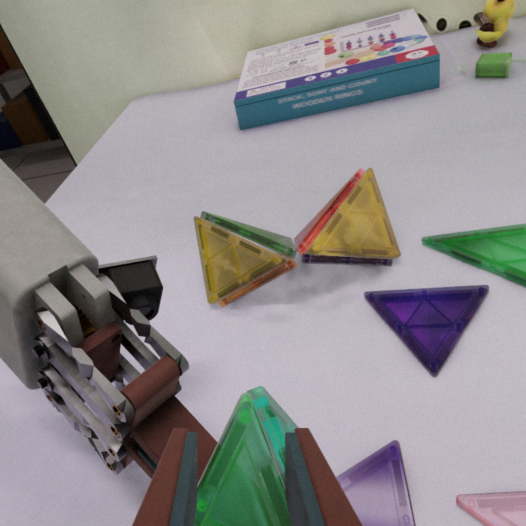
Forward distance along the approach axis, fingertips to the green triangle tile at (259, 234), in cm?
It's 19.0 cm.
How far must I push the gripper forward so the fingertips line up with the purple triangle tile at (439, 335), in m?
About 0.128 m, forward only.
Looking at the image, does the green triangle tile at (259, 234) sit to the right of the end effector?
Yes.
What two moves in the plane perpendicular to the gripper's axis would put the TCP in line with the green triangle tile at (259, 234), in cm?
It's 1.7 cm right and 6.2 cm up.
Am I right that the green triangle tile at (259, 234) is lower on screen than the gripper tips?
No.
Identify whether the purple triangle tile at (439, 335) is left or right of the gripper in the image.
I'd say right.
